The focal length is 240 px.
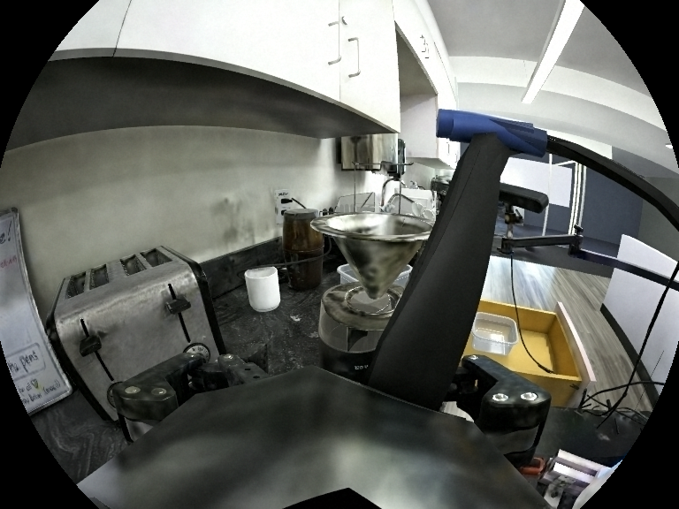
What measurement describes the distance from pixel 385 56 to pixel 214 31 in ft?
1.964

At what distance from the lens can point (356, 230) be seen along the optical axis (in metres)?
0.252

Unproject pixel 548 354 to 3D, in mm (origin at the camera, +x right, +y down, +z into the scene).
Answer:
(636, 305, 493)

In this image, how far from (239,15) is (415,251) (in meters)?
0.371

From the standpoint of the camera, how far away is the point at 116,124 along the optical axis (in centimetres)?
27.6

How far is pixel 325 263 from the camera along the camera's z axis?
84.2 cm

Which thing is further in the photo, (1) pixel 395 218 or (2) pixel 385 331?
(1) pixel 395 218

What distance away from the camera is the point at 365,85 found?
0.491 m

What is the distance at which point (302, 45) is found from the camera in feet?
0.972

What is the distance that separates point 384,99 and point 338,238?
1.984ft

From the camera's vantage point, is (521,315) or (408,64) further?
(408,64)

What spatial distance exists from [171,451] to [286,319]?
0.526 meters

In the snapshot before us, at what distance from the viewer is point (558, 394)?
1.085 ft

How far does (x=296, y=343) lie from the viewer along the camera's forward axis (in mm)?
435

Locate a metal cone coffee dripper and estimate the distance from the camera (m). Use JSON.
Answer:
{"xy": [373, 254], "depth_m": 0.184}

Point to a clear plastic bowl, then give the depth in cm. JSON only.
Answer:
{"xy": [502, 336], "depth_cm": 62.0}

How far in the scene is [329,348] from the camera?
239 mm

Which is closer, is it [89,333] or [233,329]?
[89,333]

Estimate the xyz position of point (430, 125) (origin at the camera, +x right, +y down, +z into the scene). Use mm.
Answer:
(645, -922, 1466)
